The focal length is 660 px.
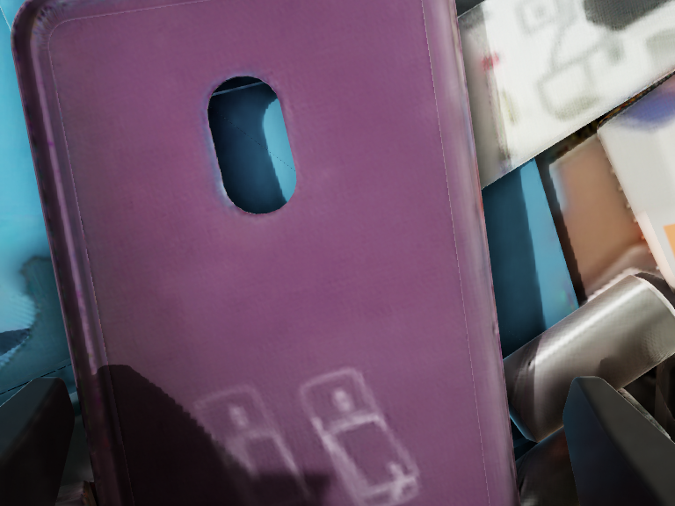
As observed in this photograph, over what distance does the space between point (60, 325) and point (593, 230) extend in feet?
0.364

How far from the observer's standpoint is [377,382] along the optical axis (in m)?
0.116

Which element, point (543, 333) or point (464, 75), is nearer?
point (464, 75)

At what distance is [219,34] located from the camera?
4.36 inches

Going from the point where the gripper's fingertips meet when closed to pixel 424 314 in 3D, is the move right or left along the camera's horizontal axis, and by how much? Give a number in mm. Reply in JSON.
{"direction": "right", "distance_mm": 18}

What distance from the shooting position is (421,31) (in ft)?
0.363

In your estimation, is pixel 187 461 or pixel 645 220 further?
pixel 645 220

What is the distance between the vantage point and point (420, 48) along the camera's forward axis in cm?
11.1

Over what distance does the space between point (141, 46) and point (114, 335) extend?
0.162 ft

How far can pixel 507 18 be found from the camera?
12.0 centimetres

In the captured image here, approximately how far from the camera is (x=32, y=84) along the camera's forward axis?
11.0 cm

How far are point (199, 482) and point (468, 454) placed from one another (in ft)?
0.157

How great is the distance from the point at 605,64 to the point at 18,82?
104 mm

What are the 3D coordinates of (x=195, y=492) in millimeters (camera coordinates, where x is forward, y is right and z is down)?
(118, -25, 43)

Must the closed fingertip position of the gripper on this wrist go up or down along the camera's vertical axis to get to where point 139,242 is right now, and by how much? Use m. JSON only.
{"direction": "up", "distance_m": 0.026}

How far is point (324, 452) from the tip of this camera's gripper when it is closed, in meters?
0.014

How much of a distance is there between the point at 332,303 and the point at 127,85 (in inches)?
1.99

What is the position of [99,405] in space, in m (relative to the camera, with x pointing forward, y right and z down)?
(0.116, -0.041, 0.027)

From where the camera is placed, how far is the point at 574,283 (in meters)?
0.145

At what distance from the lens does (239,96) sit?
124 millimetres

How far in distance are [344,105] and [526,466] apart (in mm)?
81

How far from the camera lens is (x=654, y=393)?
151mm

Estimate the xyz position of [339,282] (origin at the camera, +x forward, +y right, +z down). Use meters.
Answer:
(0.114, 0.000, 0.005)

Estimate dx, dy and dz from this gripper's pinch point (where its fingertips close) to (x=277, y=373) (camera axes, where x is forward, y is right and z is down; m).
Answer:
(0.007, -0.007, -0.003)
